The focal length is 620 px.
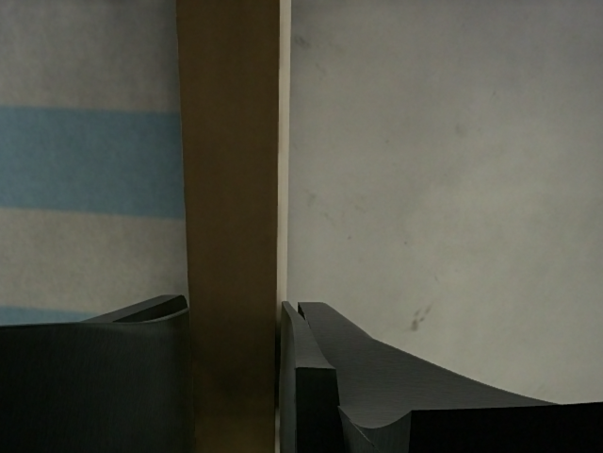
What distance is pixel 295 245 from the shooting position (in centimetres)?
22.0

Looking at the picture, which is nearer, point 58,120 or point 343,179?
point 58,120

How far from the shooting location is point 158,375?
7.7 cm

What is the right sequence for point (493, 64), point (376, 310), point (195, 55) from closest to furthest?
point (195, 55) → point (493, 64) → point (376, 310)

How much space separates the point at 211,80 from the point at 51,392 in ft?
0.13

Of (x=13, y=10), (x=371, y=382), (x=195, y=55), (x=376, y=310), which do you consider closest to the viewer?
(x=371, y=382)

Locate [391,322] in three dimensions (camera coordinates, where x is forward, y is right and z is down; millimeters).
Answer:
(231, 34, 36)

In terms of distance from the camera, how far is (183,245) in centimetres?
11.2

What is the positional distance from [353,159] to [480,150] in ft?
0.14

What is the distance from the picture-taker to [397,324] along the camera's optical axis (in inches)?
9.11

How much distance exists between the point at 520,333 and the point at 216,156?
7.47 inches

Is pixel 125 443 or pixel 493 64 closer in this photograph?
pixel 125 443

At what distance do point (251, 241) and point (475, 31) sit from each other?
14.5cm

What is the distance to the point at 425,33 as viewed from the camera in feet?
0.64

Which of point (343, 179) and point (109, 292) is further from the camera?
point (343, 179)

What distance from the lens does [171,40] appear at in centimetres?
9.9

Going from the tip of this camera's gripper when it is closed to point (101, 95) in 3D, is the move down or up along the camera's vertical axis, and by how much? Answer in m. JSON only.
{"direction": "up", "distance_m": 0.032}

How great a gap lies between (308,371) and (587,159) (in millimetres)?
199

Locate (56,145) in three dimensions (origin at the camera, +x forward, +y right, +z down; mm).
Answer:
(109, -43, -14)

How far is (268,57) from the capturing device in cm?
7.0

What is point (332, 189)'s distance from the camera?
213 mm

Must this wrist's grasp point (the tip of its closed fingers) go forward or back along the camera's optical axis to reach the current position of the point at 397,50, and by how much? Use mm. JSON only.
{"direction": "forward", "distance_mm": 95}

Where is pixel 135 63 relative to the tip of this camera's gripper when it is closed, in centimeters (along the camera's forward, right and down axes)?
(-0.1, -1.7, -3.7)

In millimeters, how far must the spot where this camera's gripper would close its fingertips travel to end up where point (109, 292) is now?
31

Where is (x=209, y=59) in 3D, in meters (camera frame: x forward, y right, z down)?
(0.070, -0.010, -0.019)

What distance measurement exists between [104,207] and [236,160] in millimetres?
47

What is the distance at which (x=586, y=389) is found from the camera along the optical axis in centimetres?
24.2
